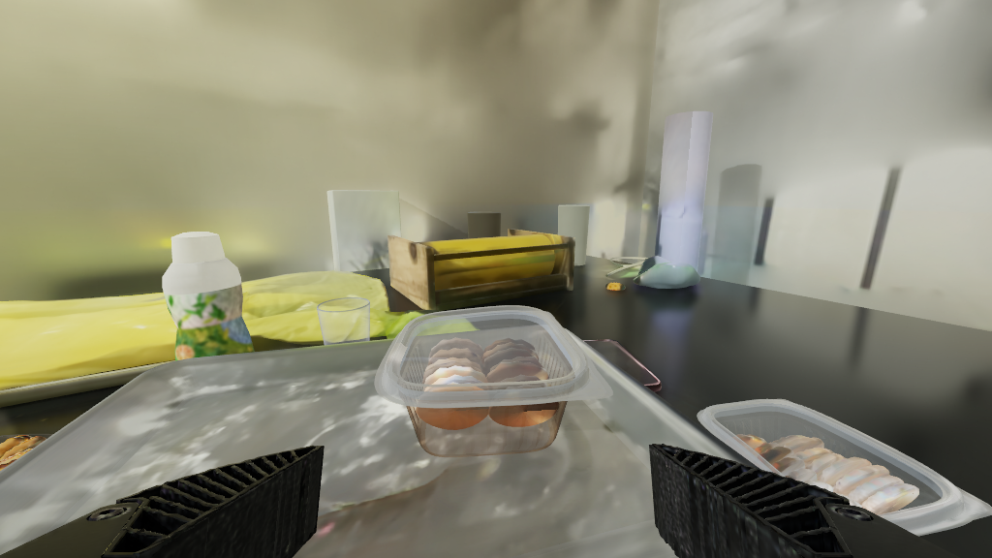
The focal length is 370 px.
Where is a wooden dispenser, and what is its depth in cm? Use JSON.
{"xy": [419, 288], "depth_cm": 82.3}
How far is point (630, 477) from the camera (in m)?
0.193
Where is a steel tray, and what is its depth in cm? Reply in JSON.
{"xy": [128, 375], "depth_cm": 49.5}
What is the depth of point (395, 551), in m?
0.153
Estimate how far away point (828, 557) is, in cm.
6.1
